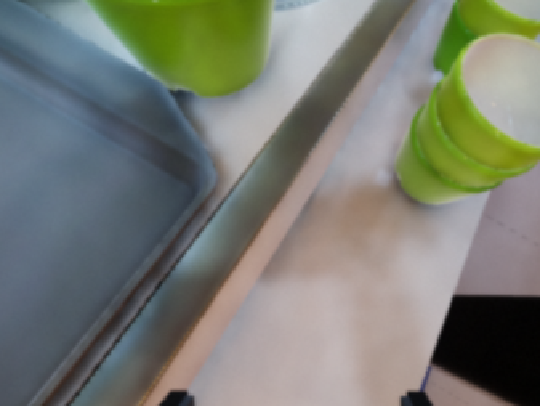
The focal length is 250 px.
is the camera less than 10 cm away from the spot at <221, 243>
No
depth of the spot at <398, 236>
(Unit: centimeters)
About 25.7 cm
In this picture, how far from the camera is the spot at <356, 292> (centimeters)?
About 24.1 cm
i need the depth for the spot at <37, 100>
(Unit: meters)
About 0.193 m
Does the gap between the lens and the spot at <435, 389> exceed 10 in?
Yes
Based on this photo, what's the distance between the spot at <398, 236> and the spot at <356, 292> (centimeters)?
About 8.1 cm
